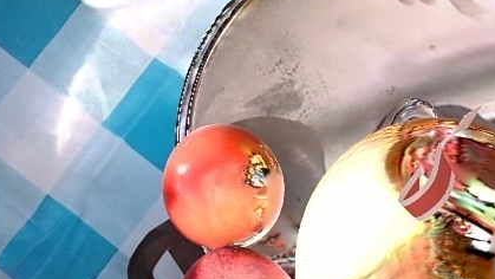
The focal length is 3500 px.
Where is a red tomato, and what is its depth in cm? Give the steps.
Position in the image: (217, 186)
Edge pixels: (162, 186), (283, 186)
Span in the image = 283 - 162 = 121 px
Real span: about 6.8 cm
Depth = focal length * real span / span in the image = 3500 * 6.8 / 121 = 196.7 cm
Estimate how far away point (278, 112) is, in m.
2.01
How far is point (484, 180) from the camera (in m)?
1.86
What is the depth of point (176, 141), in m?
2.01
